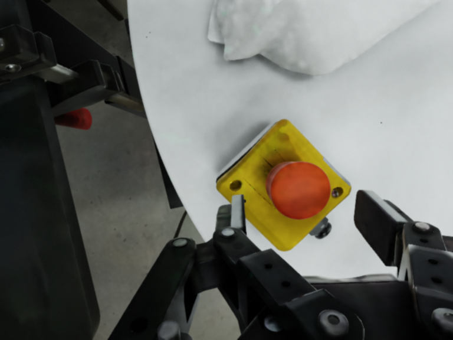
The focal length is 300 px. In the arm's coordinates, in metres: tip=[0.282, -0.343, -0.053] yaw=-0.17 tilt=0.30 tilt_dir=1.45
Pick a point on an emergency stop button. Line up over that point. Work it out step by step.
Emergency stop button: pixel (271, 192)
Going straight down, the gripper lands at: (291, 201)
Offset right in the picture ≈ -0.012 m
Offset up in the picture ≈ 0.006 m
Picture right, in the arm's axes = (cos(yaw), sin(yaw)) = (cos(-0.17), sin(-0.17)) = (0.986, -0.169)
Picture up, in the arm's axes = (-sin(yaw), cos(yaw)) = (0.169, 0.986)
Move = offset right × picture right + offset up × picture up = -0.012 × (0.986, -0.169) + 0.006 × (0.169, 0.986) = (-0.011, 0.008) m
Goal = tip + move = (0.282, -0.343) + (-0.011, 0.008) = (0.271, -0.335) m
Length of the move = √((-0.011)² + 0.008²) = 0.014 m
Lined up before the move (within 0.02 m)? 0.014 < 0.02, so yes
